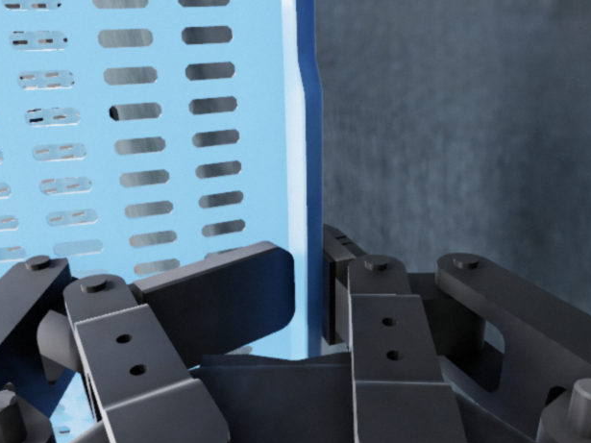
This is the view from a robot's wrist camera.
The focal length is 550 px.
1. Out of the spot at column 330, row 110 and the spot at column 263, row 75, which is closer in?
the spot at column 263, row 75
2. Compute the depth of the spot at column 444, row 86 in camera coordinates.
Its depth is about 208 mm.
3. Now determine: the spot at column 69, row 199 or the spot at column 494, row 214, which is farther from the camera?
The spot at column 494, row 214 is the farther one.
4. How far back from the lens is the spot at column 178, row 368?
Its depth is about 76 mm.
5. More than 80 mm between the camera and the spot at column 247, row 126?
yes
